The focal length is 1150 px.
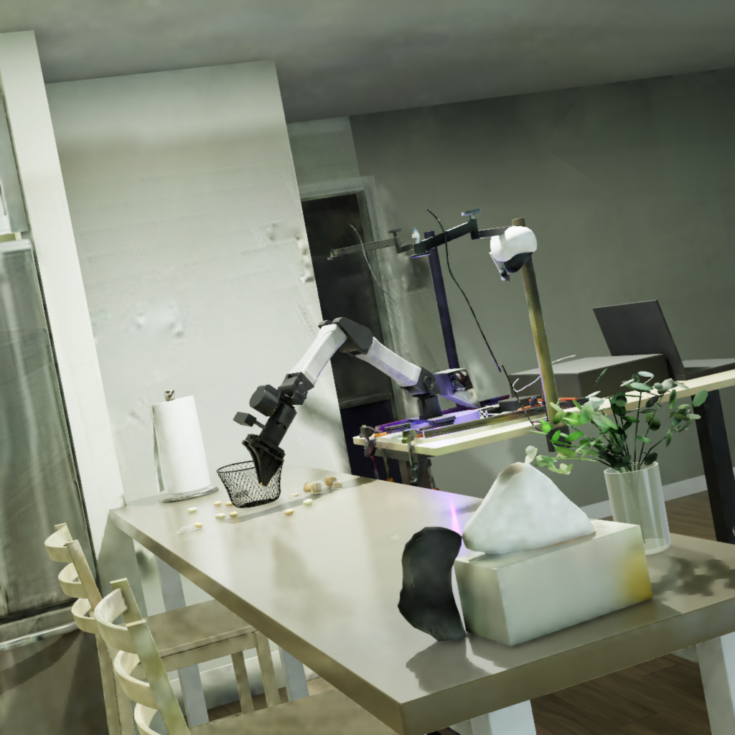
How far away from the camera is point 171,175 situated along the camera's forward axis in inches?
173.61

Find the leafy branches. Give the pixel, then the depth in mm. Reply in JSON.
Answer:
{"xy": [619, 440], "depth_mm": 1806}

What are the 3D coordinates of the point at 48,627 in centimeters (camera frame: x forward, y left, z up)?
(350.8, 97.4, -79.4)

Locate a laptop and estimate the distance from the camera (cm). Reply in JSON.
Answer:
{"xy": [636, 331], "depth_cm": 350.4}

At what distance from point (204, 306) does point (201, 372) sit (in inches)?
10.05

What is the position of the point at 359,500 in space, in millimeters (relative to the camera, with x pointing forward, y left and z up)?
(2847, 20, -330)

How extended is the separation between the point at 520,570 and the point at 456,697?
0.634ft

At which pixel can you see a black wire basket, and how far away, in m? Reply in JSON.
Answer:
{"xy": [255, 503], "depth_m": 3.073}

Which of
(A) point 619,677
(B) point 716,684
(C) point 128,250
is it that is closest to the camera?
(B) point 716,684

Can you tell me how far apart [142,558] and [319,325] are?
1.652m

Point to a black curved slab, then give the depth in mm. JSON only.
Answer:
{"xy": [422, 577], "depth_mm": 1469}

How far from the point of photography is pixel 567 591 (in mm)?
1473

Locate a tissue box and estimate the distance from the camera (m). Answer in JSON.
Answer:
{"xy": [561, 591], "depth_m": 1.469}

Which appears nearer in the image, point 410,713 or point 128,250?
point 410,713

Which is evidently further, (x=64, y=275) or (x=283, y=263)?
(x=283, y=263)

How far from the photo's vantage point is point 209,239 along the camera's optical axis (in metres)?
4.451

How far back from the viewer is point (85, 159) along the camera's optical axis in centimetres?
430.6

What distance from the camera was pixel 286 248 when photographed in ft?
14.930

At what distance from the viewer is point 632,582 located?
4.973ft

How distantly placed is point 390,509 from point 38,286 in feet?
4.953

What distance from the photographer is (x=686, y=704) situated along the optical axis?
3554mm

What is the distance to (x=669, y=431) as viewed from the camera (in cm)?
176.1
